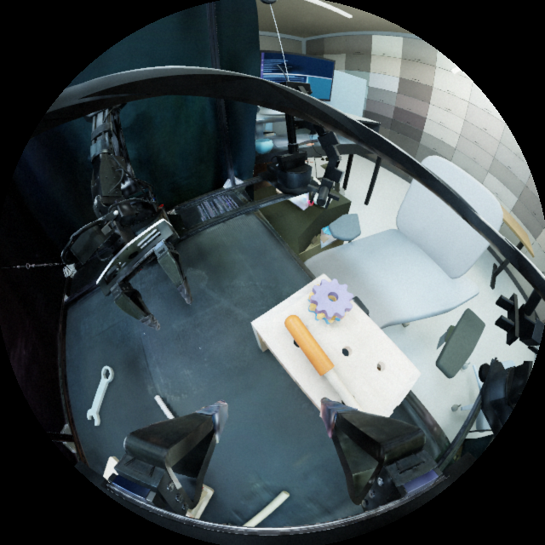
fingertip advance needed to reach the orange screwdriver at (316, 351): 77 mm
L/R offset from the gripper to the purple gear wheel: 71 mm right
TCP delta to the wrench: 379 mm left, then 156 mm down, then 138 mm forward
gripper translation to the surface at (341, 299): 82 mm right, then 61 mm up, then 105 mm forward
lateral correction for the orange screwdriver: right
